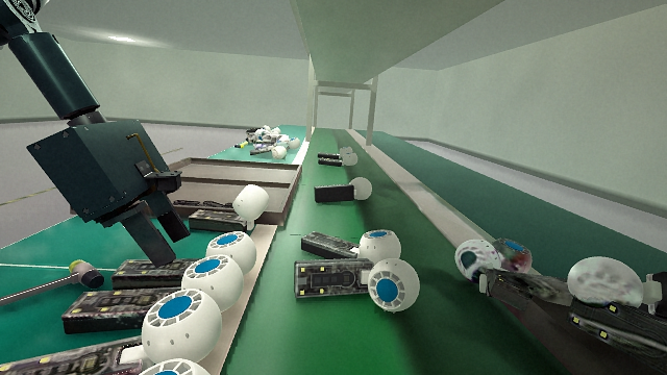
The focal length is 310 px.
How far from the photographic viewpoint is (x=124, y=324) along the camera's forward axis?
32.1 centimetres

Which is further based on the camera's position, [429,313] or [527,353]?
[429,313]

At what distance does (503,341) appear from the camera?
36.3cm

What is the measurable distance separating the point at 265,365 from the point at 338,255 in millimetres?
226

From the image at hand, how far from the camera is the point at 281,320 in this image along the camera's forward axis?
0.37 m

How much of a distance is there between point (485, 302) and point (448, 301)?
5.2 centimetres

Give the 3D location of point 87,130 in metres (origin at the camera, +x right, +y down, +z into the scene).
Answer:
(-0.236, -0.054, 0.302)

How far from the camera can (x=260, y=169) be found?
3.666ft

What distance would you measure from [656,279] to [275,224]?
546 mm

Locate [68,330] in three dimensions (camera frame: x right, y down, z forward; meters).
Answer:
(-0.262, 0.141, 0.311)

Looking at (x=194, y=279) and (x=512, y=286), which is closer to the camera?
(x=194, y=279)

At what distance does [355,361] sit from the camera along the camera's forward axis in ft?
1.04

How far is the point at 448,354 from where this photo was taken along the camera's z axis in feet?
1.10

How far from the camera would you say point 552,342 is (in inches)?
13.33

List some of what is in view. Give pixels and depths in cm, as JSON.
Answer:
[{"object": "small hammer", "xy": [85, 273], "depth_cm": 38.6}]

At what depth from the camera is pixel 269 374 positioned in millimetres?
296

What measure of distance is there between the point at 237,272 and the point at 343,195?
0.51m

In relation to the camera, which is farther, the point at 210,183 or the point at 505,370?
the point at 210,183
